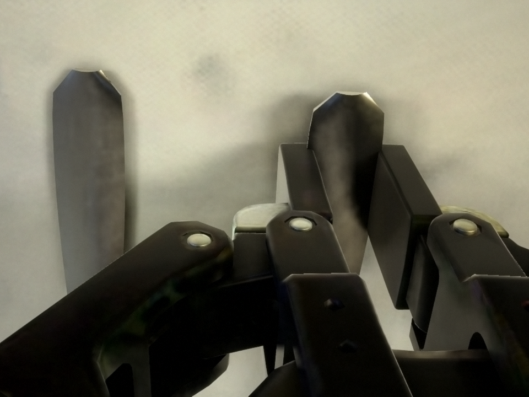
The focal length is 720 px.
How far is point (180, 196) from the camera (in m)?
0.184
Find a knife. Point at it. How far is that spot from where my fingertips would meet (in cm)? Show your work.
Where the fingertips would meet: at (335, 182), depth ≈ 17.3 cm
Knife: at (97, 120), depth ≈ 17.0 cm
Ahead = object depth - fingertip depth = 17.0 - 17.3 = -0.3 cm
Right of the fingertips ≈ -5.7 cm
Down from the fingertips ≈ -1.4 cm
Total distance = √(ahead² + right² + down²) = √((-0.3)² + (-5.7)² + (-1.4)²) = 5.9 cm
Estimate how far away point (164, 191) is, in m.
0.183
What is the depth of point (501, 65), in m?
0.167
